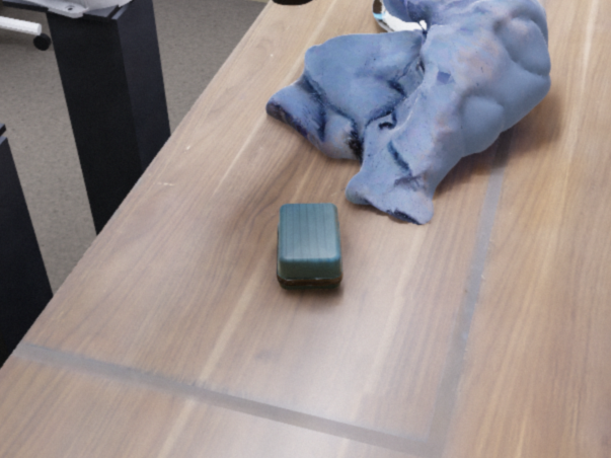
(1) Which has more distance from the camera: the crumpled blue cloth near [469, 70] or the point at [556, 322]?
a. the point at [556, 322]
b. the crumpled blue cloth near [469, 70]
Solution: b.
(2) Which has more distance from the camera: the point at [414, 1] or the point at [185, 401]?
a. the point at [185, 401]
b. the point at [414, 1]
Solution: b.
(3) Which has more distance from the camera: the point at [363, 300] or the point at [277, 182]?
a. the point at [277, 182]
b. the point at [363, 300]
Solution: a.
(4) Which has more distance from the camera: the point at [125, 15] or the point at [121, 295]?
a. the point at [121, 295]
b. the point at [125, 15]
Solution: b.
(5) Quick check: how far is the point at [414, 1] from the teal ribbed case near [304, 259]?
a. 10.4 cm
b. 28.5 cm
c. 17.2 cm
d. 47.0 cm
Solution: d.
